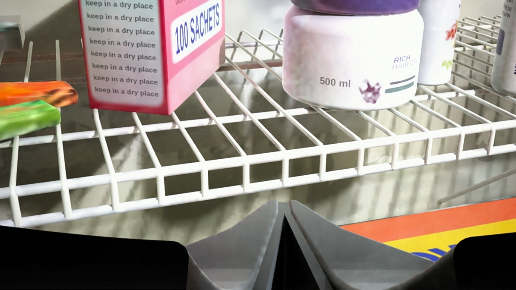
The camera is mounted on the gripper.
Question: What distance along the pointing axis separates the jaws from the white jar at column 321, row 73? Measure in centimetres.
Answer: 26.0 centimetres.

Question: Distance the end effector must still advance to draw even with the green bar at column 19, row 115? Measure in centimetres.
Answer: 20.5 centimetres.

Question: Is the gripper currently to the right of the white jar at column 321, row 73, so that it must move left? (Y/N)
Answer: N.

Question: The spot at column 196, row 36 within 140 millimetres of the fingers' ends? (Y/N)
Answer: N.

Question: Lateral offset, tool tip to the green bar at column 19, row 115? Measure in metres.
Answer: Left 0.163 metres.

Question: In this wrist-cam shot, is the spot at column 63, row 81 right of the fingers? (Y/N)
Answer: N.

